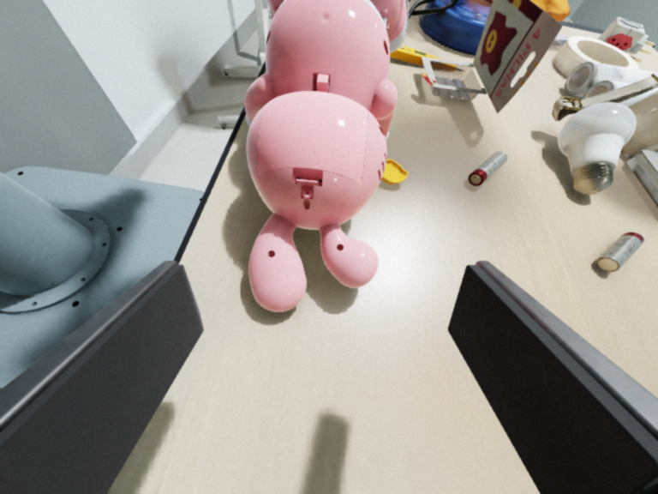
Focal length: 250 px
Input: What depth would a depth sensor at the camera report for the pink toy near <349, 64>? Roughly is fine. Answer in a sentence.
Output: The picture puts the pink toy near <349, 64> at a depth of 15 cm.
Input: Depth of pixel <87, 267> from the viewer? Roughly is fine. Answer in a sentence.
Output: Relative to the camera, pixel <87, 267> sits at a depth of 55 cm.
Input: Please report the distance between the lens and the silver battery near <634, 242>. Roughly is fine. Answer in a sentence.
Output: The silver battery near <634, 242> appears at a camera distance of 21 cm.
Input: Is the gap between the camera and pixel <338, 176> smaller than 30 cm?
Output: Yes
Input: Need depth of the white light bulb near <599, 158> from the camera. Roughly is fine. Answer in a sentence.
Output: From the viewpoint of this photo, the white light bulb near <599, 158> is 23 cm away.
